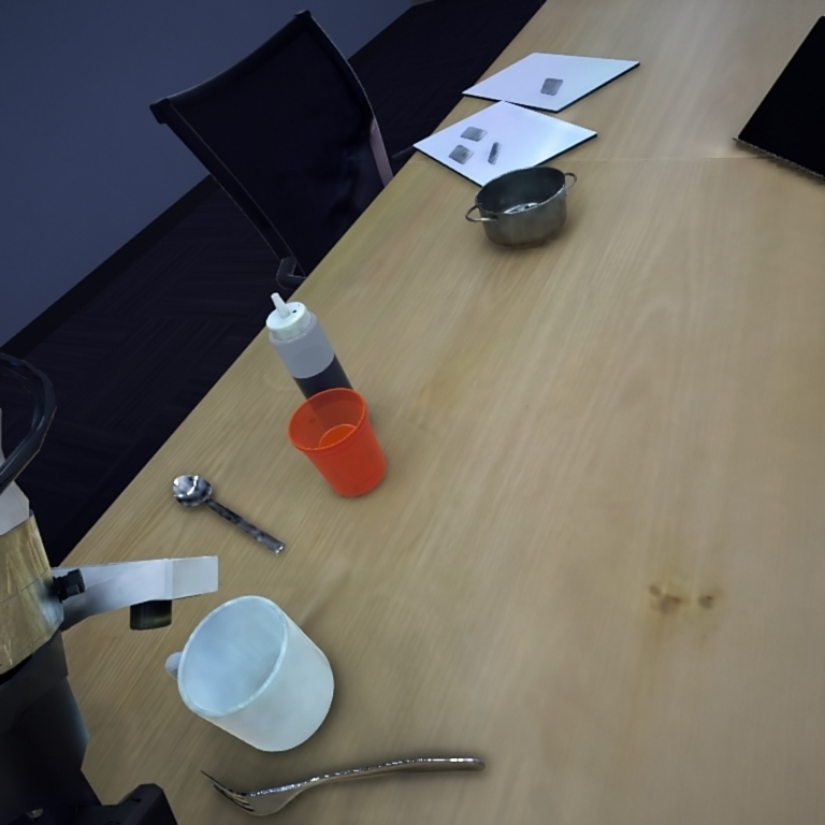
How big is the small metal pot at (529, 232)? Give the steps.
True span ≈ 12.6 cm
Edges: (477, 193), (567, 217)
Span in the image = √((567 - 477)² + (217 - 193)²) = 93 px
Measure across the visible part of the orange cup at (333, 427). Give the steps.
True span ≈ 10.2 cm
Edges: (308, 399), (380, 479)
Span in the image = √((380 - 308)² + (479 - 399)²) = 108 px
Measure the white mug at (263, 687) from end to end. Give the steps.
True span ≈ 11.0 cm
Edges: (199, 623), (311, 735)
Span in the image = √((311 - 199)² + (735 - 623)²) = 158 px
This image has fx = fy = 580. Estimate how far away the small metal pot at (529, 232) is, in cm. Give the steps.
Depth = focal length · true span / span in the image = 580 · 12.6 / 93 = 78.6 cm
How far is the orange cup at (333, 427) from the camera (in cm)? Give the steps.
Depth = focal length · true span / span in the image = 580 · 10.2 / 108 = 54.8 cm
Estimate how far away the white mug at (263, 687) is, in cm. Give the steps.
Depth = focal length · true span / span in the image = 580 · 11.0 / 158 = 40.4 cm
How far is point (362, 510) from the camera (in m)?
0.544
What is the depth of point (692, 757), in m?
0.341
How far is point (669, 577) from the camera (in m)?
0.417
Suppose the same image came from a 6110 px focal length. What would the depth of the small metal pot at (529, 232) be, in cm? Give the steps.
Depth = focal length · true span / span in the image = 6110 · 12.6 / 93 = 827.8 cm
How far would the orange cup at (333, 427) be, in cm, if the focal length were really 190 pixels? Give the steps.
Depth = focal length · true span / span in the image = 190 · 10.2 / 108 = 17.9 cm
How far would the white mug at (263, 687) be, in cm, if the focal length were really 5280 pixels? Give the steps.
Depth = focal length · true span / span in the image = 5280 · 11.0 / 158 = 367.6 cm
